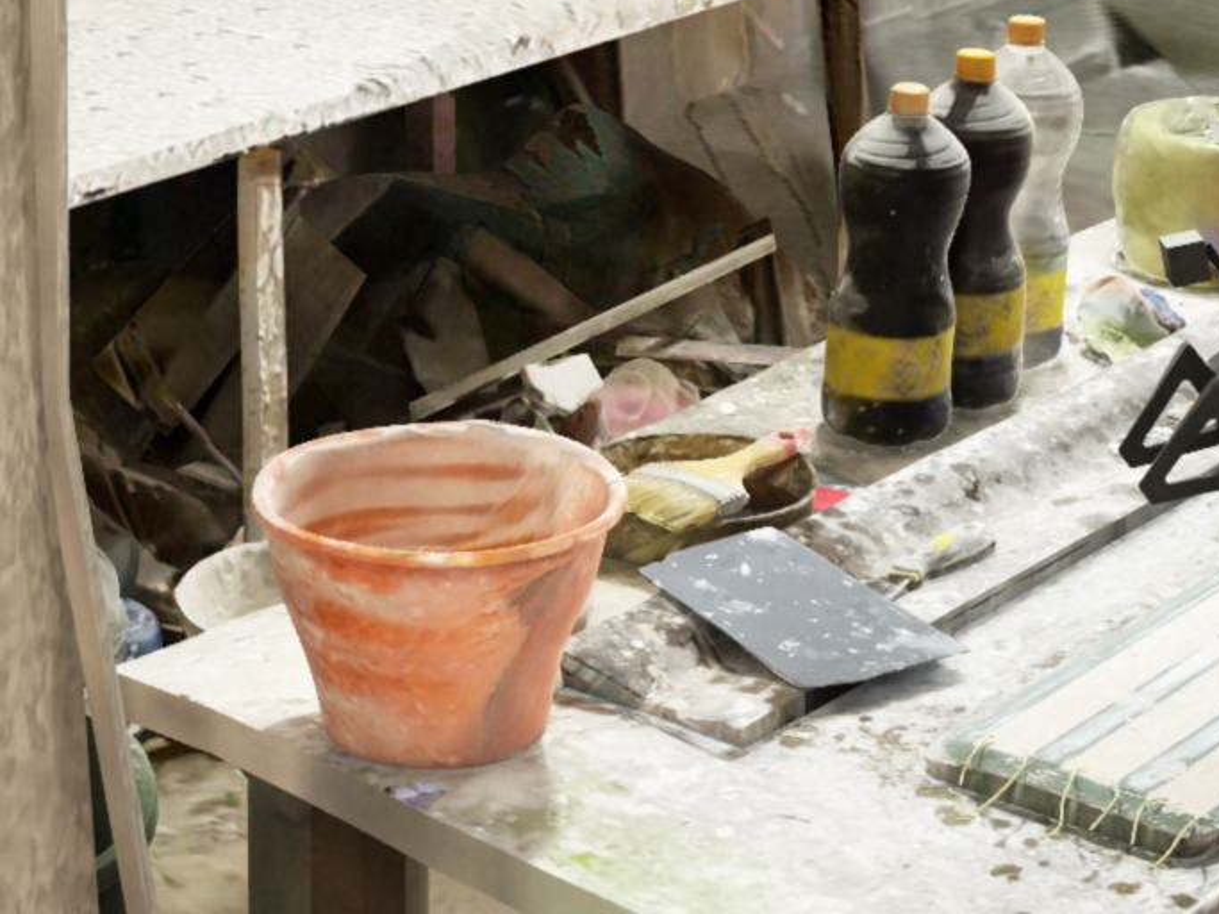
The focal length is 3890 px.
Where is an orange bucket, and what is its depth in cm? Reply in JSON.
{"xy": [429, 588], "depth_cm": 242.1}
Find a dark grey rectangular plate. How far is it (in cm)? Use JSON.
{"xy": [787, 623], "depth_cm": 269.0}
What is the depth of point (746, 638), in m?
2.663
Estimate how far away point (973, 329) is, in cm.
314.5
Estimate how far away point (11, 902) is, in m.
1.700
